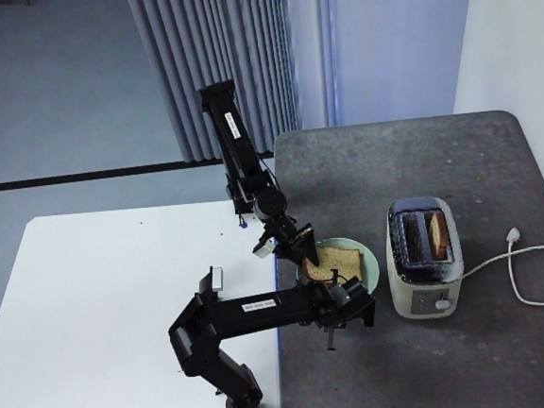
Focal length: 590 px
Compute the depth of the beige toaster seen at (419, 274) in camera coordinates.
Around 1.28 m.
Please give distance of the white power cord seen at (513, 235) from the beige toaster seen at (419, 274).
Around 0.37 m.
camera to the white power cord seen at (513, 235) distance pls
Around 1.49 m.
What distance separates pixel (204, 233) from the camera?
Around 1.65 m.
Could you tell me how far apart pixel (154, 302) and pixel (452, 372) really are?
Around 0.75 m.
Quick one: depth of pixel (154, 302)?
Around 1.52 m.
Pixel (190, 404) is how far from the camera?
Around 1.34 m.
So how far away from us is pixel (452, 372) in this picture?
Around 1.31 m.
